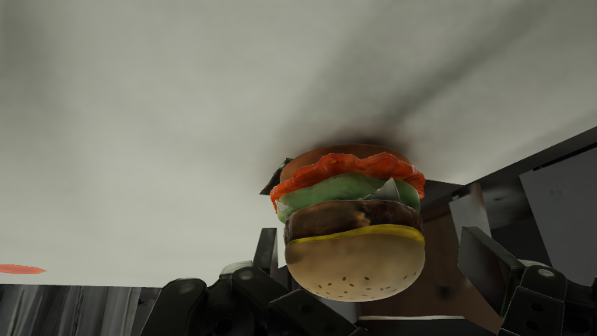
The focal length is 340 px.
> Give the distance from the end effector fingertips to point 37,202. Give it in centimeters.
The gap from the gripper tips to point 37,202 is around 20.1 centimeters.
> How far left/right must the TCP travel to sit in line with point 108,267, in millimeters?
The side offset from the fingertips to point 108,267 works out to 270 millimeters left.
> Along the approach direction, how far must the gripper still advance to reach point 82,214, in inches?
Ignoring sideways offset, point 82,214 is ahead of the fingertips along the gripper's axis by 2.3 inches.
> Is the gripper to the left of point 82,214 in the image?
No.
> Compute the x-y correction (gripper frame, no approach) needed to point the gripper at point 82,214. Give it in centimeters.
To center point 82,214 on the tool axis, the gripper moves 18.3 centimeters left and 1.5 centimeters down.
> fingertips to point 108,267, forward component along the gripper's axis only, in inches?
For the fingertips to be even with point 108,267, the arm must advance 8.4 inches.
